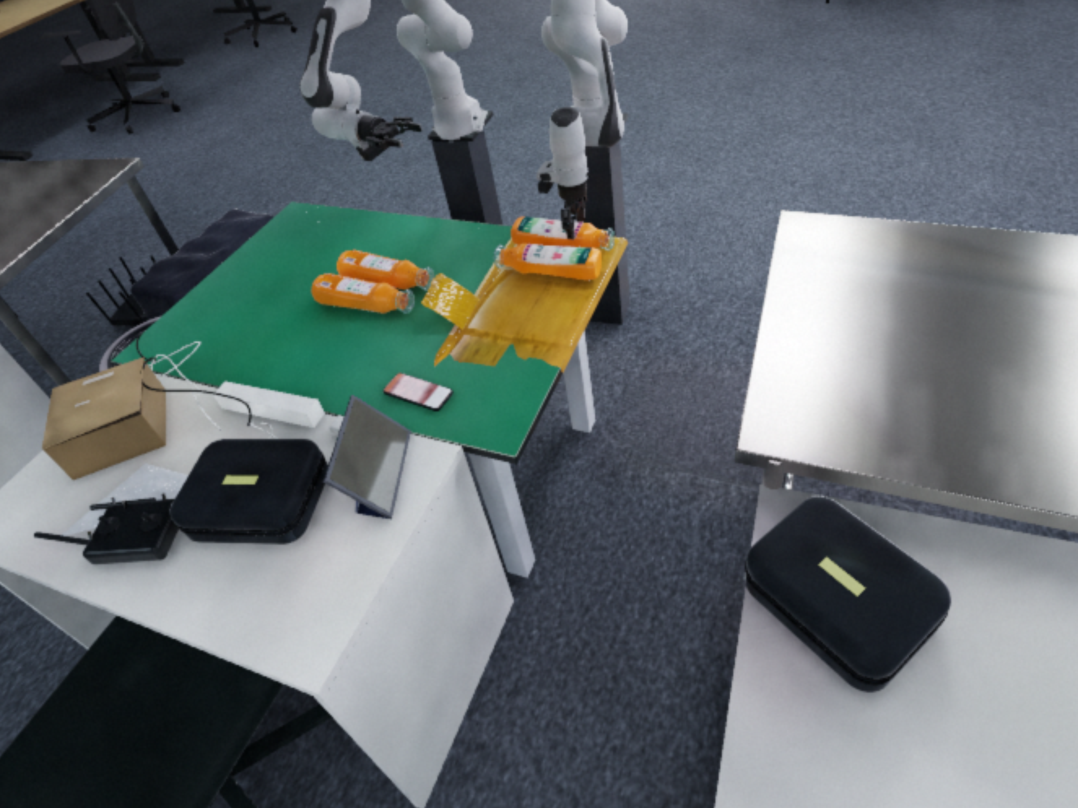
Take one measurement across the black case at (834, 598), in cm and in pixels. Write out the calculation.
Real size ≈ 21.4 cm
Edge pixels: (799, 638), (889, 539)
Apparent size = √((889 - 799)² + (638 - 539)²) = 134 px
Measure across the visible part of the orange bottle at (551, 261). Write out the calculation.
Real size ≈ 26.4 cm
Edge pixels: (504, 259), (601, 264)
Apparent size = √((601 - 504)² + (264 - 259)²) = 97 px
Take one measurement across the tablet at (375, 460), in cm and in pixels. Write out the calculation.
Real size ≈ 15.7 cm
Edge pixels: (333, 447), (403, 469)
Apparent size = √((403 - 333)² + (469 - 447)²) = 73 px
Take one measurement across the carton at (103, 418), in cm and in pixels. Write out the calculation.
Real size ≈ 22.7 cm
Edge pixels: (88, 375), (119, 463)
Apparent size = √((119 - 88)² + (463 - 375)²) = 93 px
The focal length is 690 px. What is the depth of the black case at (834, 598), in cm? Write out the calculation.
Depth = focal length · real size / apparent size = 690 · 21.4 / 134 = 110.2 cm
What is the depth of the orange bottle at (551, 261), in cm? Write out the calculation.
Depth = focal length · real size / apparent size = 690 · 26.4 / 97 = 187.8 cm
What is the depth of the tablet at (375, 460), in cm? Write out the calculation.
Depth = focal length · real size / apparent size = 690 · 15.7 / 73 = 148.4 cm
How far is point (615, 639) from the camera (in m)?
1.845
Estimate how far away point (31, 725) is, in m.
1.392
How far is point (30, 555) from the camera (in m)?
1.420
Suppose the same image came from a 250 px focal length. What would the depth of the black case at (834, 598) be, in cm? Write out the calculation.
Depth = focal length · real size / apparent size = 250 · 21.4 / 134 = 39.9 cm
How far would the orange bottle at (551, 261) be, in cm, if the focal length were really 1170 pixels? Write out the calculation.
Depth = focal length · real size / apparent size = 1170 · 26.4 / 97 = 318.4 cm
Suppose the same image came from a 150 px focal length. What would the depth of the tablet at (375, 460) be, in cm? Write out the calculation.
Depth = focal length · real size / apparent size = 150 · 15.7 / 73 = 32.3 cm
